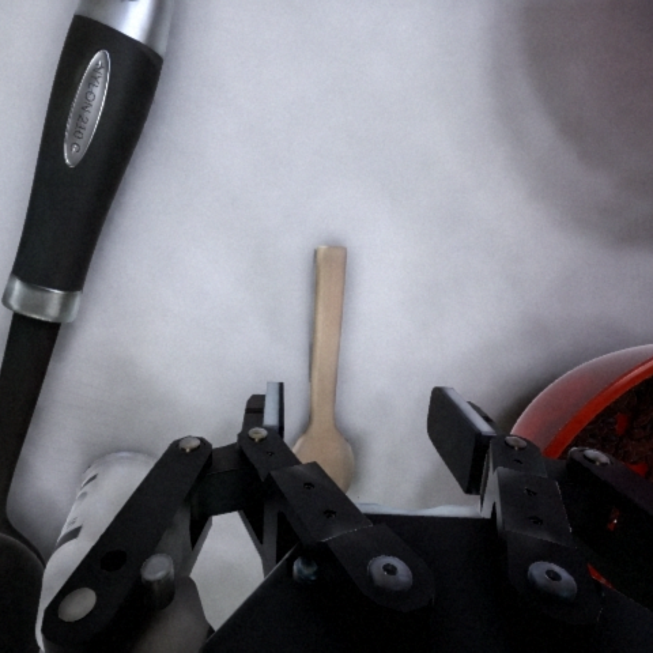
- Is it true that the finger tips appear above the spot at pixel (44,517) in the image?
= yes
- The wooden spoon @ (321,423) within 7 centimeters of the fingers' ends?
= yes
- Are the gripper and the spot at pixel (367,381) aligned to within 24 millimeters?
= yes
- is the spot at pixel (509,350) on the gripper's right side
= yes
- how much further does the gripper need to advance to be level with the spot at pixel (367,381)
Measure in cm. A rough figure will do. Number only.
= 3
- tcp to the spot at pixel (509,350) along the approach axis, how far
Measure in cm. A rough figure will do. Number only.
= 4
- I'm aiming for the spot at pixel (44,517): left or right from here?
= left
